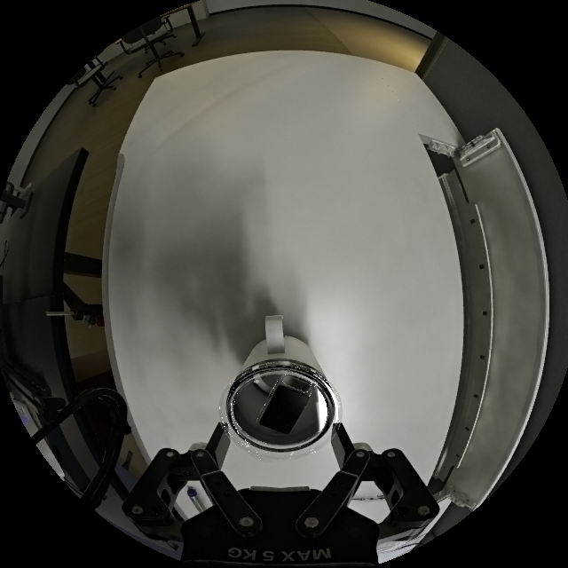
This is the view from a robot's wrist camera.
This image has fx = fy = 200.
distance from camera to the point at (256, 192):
0.245 m
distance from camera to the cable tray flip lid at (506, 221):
0.208 m
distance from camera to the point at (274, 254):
0.240 m
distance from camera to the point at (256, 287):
0.237 m
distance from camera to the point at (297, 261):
0.239 m
